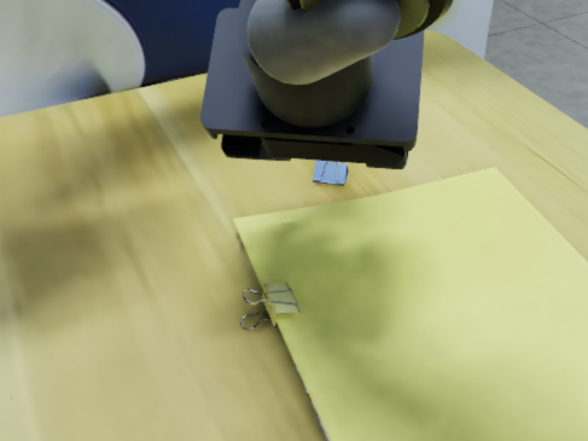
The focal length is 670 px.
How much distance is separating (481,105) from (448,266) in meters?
0.22

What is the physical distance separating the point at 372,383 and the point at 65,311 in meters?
0.19

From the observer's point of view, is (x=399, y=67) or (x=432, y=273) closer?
(x=399, y=67)

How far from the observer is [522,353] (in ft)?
1.24

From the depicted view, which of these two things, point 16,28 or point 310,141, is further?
point 16,28

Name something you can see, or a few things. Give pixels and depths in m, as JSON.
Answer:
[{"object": "blue binder clip", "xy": [333, 177], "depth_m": 0.510}, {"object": "pale yellow binder clip", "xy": [275, 291], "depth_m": 0.404}, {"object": "yellow paper sheet", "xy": [420, 354], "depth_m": 0.375}]

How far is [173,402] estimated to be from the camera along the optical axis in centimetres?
36.8

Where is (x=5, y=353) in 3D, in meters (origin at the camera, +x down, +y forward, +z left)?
(0.075, 0.400, 0.163)

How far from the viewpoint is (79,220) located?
0.49m

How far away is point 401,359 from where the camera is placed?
0.37 meters

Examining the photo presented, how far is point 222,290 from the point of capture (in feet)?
1.41

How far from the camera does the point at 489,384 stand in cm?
36.0

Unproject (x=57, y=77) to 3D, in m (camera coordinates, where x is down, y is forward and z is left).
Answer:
(-0.124, 0.606, 0.204)

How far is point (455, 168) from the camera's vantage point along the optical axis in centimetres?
52.3

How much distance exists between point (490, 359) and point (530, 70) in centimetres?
203.4

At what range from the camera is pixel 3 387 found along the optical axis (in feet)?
1.25

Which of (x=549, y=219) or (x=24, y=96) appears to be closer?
(x=549, y=219)

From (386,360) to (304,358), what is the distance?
0.150 feet
